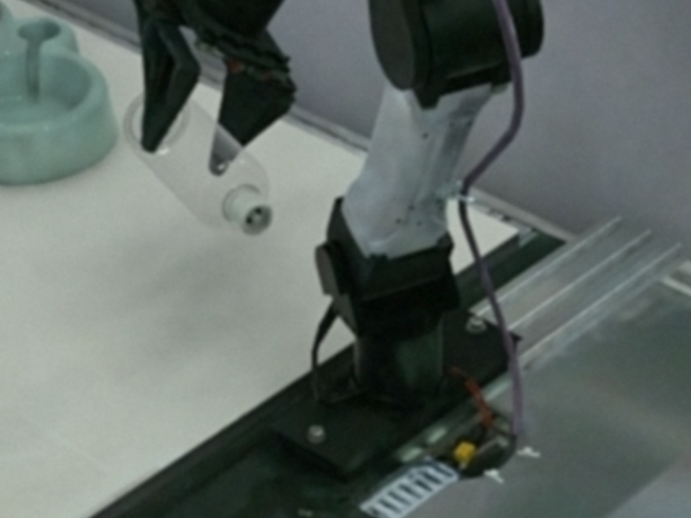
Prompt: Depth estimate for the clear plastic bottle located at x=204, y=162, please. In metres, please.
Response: 1.83

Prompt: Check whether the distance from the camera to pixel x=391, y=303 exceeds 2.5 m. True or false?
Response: False

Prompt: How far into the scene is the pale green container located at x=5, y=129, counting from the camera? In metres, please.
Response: 2.16

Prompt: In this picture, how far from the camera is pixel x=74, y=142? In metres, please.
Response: 2.18

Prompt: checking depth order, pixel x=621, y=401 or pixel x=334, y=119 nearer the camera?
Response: pixel x=621, y=401

